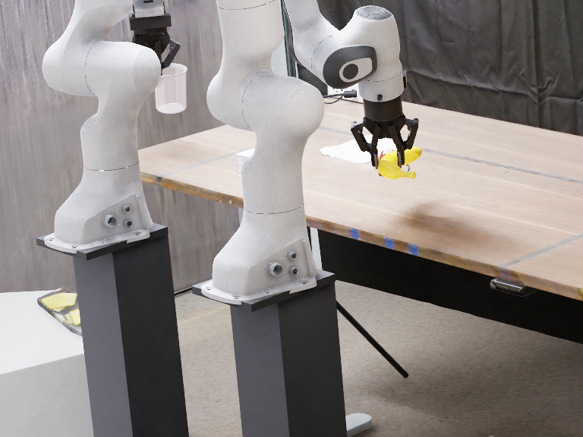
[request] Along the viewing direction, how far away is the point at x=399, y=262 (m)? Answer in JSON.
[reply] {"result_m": 5.53}
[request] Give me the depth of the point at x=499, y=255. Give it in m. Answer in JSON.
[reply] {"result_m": 4.22}
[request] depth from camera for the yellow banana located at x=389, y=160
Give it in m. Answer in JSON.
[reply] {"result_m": 4.48}
